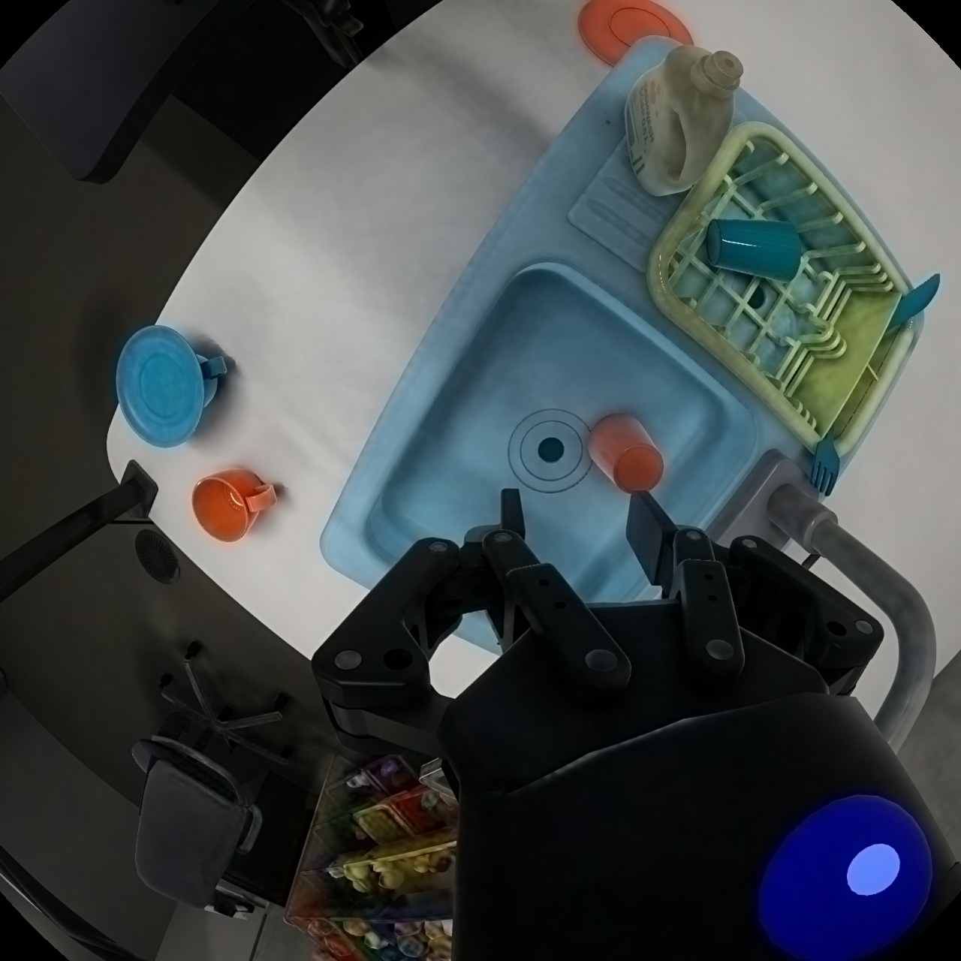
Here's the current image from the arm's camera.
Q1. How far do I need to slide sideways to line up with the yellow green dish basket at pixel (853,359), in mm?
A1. Right: 199 mm

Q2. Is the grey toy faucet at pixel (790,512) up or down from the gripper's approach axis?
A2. Down

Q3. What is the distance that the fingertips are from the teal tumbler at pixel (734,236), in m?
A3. 0.189 m

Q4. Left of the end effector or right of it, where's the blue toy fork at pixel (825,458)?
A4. Right

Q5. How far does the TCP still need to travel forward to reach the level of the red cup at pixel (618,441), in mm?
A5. 78 mm

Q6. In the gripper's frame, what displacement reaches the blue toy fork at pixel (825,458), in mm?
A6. Right: 168 mm; up: 11 mm; forward: 44 mm

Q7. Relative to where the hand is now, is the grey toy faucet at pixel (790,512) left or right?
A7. Right

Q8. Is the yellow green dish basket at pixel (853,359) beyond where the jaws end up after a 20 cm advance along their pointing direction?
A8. Nope

